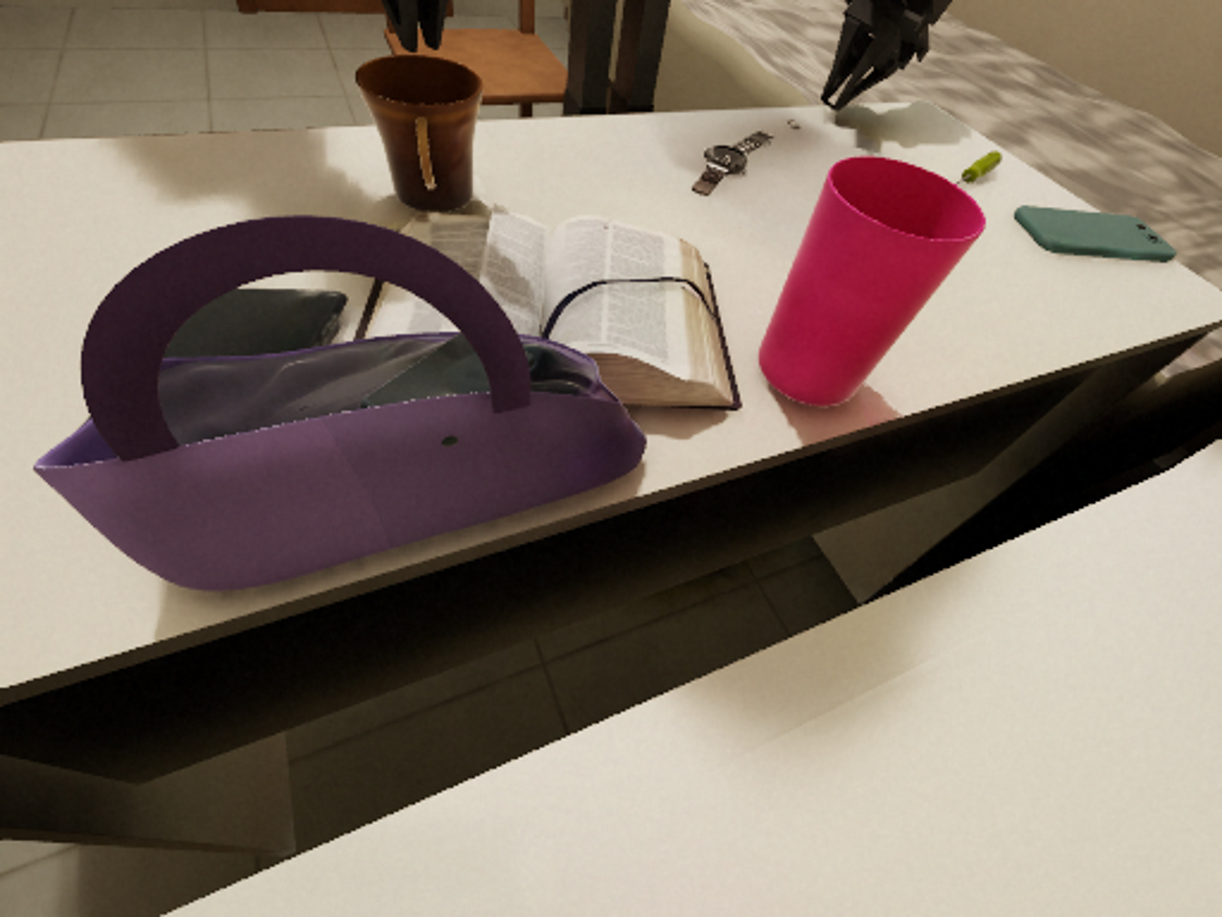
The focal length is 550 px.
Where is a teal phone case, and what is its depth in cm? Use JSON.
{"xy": [1149, 247], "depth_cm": 57.4}
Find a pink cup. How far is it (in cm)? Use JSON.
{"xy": [831, 311], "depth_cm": 32.0}
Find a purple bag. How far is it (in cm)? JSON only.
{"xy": [273, 497], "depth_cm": 20.8}
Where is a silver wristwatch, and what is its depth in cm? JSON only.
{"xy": [714, 170], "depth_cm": 56.2}
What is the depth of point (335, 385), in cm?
25.9
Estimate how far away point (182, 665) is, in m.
0.35
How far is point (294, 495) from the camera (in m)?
0.21
